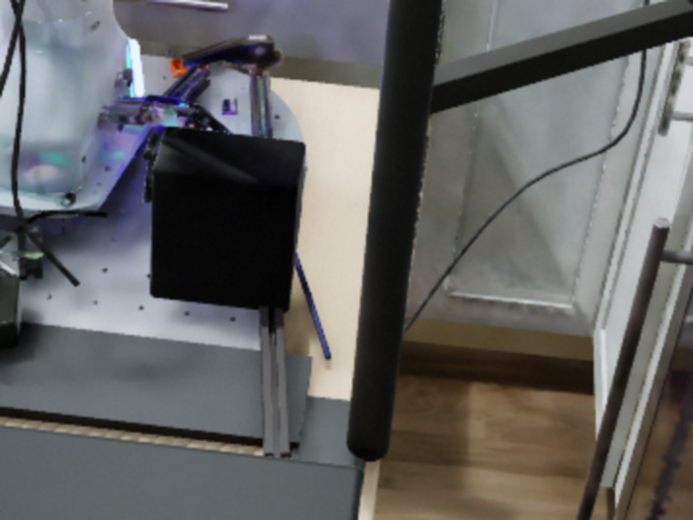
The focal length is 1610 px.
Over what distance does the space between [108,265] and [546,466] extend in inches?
43.35

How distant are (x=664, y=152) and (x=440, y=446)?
638mm

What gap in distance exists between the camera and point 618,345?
216.7 centimetres

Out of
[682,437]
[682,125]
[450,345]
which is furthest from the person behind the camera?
[450,345]

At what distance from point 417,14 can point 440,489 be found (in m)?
1.414

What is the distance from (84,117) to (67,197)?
7.3 cm

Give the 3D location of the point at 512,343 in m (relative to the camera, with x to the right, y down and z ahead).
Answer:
(0.258, 0.129, 2.510)

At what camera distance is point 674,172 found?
184.3 cm

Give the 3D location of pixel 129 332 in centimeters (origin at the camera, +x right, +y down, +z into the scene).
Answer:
(-18.4, 6.1, 138.1)

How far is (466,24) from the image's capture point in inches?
78.73

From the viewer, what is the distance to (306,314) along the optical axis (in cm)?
142.3

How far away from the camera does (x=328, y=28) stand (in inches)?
71.05

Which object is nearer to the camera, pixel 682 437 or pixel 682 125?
pixel 682 437

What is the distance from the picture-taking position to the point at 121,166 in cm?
147.7

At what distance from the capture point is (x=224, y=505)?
3.817ft

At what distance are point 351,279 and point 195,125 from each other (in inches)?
9.44

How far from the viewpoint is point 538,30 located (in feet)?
6.574

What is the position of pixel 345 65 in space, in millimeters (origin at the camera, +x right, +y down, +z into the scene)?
(-1, -249, 2059)

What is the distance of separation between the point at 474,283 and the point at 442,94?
127.5 cm

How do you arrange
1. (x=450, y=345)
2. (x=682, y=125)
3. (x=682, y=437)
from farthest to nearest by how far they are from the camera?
(x=450, y=345) > (x=682, y=125) > (x=682, y=437)

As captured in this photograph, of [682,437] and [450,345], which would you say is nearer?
[682,437]

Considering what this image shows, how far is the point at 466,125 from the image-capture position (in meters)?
2.116
